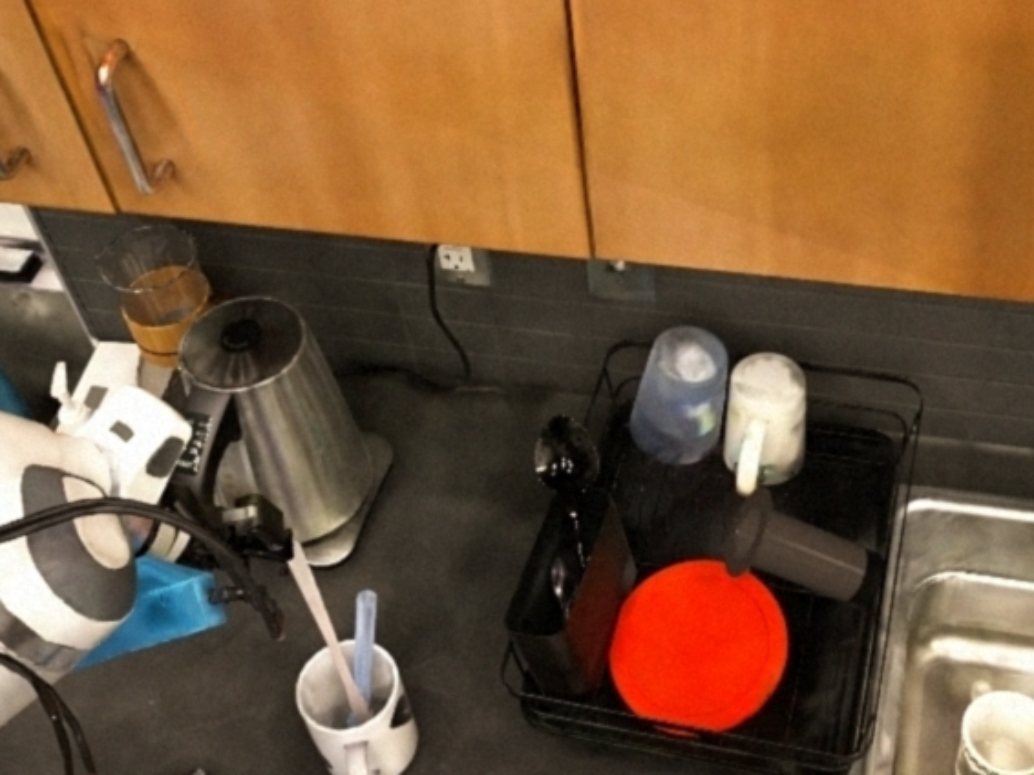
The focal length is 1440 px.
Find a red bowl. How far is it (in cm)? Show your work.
Location: (731, 660)
Endpoints: (615, 625), (785, 659)
Size in the image = sqrt((785 - 615)^2 + (659 - 625)^2) = 173 px
Real size: about 15.5 cm
Distance = focal length * real size / size in the image = 1440 * 15.5 / 173 = 129.0 cm
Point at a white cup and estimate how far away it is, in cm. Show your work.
Location: (755, 421)
Endpoints: (725, 424), (805, 424)
Size in the image = 805 - 725 = 80 px
Real size: about 7.5 cm
Distance = focal length * real size / size in the image = 1440 * 7.5 / 80 = 135.0 cm
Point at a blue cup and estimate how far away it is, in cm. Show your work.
Location: (691, 379)
Endpoints: (641, 383), (723, 406)
Size in the image = sqrt((723 - 641)^2 + (406 - 383)^2) = 85 px
Real size: about 8.0 cm
Distance = focal length * real size / size in the image = 1440 * 8.0 / 85 = 135.5 cm
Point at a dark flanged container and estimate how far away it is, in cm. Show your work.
Location: (832, 560)
Endpoints: (730, 528), (883, 566)
Size in the image = sqrt((883 - 730)^2 + (566 - 528)^2) = 158 px
Real size: about 13.7 cm
Distance = focal length * real size / size in the image = 1440 * 13.7 / 158 = 124.9 cm
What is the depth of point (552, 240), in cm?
94.2
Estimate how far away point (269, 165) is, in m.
0.948
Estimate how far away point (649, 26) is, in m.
0.802
